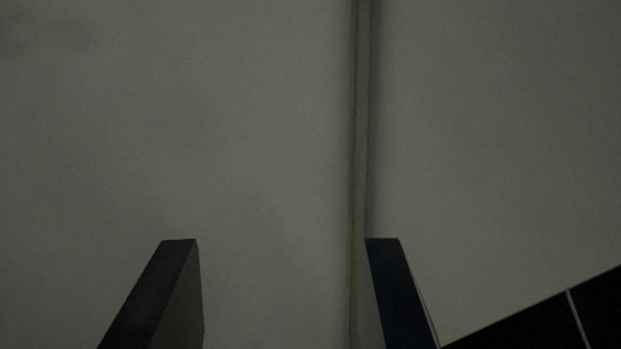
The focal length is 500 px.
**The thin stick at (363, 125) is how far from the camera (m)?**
0.152

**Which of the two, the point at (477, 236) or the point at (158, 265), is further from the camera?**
point at (477, 236)

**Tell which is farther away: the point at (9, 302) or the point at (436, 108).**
point at (9, 302)

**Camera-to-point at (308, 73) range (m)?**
0.153

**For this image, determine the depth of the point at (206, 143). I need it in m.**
0.161

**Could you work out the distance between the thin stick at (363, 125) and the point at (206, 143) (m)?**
0.051

